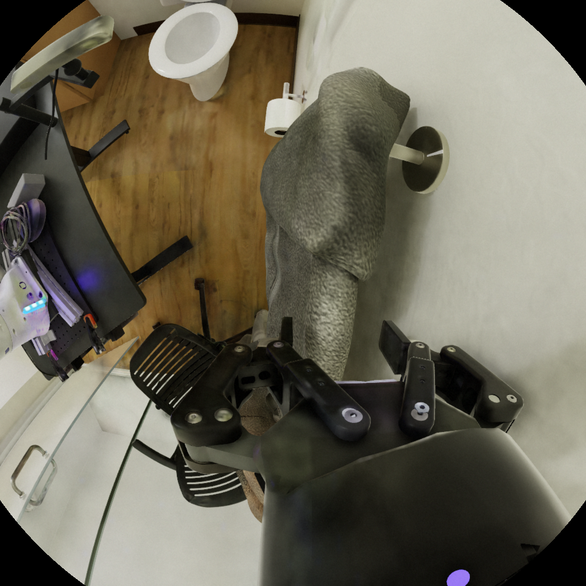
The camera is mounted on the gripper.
Is it the case that the large grey towel at pixel (304, 169) lies farther from the camera than the coil at pixel (26, 240)? Write 1 for yes and 0 for no.
Answer:
0
Check if the spot at pixel (454, 264) is closer to camera than the glass shower door at pixel (72, 399). Write 1 for yes and 0 for no.
Answer:
1
As seen in the photo, which lies farther from the camera: the black chair at pixel (199, 341) or the spot at pixel (455, 220)? Answer in a sentence.
Answer:
Of the black chair at pixel (199, 341) and the spot at pixel (455, 220), the more distant from the viewpoint is the black chair at pixel (199, 341).
Quick one: depth of the spot at pixel (315, 271)? Answer in a sentence.
Answer:
In this image, the depth of the spot at pixel (315, 271) is roughly 161 millimetres.
which one closer to camera, the spot at pixel (498, 349) or the spot at pixel (128, 237)? Answer in a sentence.
Answer:
Between the spot at pixel (498, 349) and the spot at pixel (128, 237), the one that comes first in depth is the spot at pixel (498, 349).
In this picture, how far from the camera is the spot at pixel (248, 323)? Answer in a sentence.
Answer:
The depth of the spot at pixel (248, 323) is 1371 millimetres.
How much distance separates the camera from the spot at pixel (501, 462)? Answer in a sentence.
Answer:
The spot at pixel (501, 462) is at a depth of 25 millimetres.
